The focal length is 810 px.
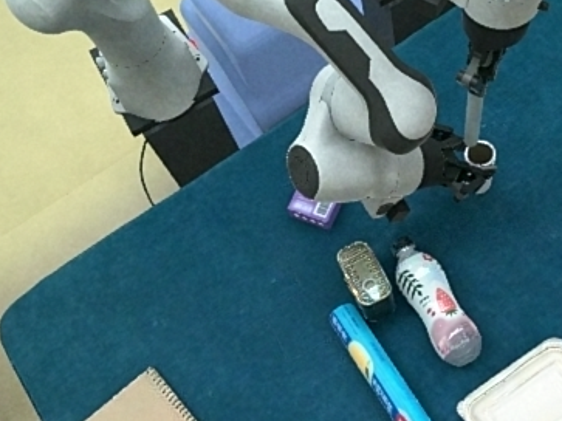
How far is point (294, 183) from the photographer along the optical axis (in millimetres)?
1054

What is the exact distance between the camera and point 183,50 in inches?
56.26

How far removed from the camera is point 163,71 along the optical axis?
1396mm

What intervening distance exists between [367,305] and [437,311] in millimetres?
103

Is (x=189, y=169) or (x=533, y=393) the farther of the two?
(x=189, y=169)

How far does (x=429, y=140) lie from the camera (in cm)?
113.5

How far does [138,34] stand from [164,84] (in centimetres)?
12.7

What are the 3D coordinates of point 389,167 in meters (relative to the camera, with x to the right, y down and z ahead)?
(0.142, -0.056, 1.067)

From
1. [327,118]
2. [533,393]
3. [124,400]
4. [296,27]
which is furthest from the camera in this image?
[124,400]

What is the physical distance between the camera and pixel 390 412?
1.153 m

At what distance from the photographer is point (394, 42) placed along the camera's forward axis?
1594 mm

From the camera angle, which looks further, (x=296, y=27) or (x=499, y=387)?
(x=499, y=387)

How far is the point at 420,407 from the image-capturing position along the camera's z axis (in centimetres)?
114.9

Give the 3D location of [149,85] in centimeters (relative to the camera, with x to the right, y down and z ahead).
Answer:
(-21.6, -20.5, 140.6)

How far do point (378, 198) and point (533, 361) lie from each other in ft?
1.070

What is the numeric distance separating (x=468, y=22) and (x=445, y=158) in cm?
31.4

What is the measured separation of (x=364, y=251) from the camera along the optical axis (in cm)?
121.3
